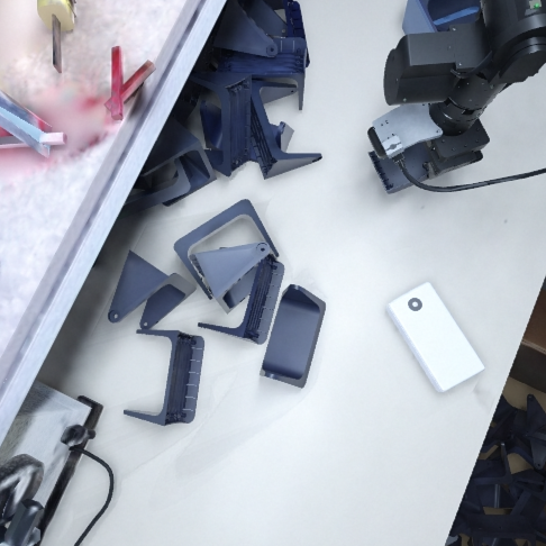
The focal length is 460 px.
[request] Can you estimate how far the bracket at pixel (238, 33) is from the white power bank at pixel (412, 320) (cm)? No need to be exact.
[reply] 51 centimetres
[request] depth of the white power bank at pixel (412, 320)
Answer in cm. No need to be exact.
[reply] 69 centimetres
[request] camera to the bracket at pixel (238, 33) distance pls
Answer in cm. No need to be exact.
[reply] 71 centimetres
